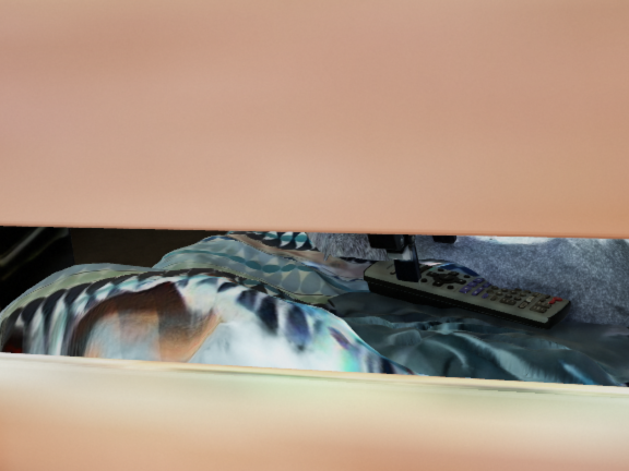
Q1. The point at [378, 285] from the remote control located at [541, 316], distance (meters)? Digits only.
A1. 0.166

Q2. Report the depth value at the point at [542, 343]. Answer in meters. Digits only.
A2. 0.846

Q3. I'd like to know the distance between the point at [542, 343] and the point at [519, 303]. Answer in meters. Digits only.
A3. 0.105

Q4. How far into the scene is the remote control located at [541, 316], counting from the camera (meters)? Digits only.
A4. 0.925

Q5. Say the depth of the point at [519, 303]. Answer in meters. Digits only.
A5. 0.947

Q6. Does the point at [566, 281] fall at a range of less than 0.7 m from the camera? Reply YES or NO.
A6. NO

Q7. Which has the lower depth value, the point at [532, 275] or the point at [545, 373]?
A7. point at [545, 373]

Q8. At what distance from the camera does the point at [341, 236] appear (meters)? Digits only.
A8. 1.059

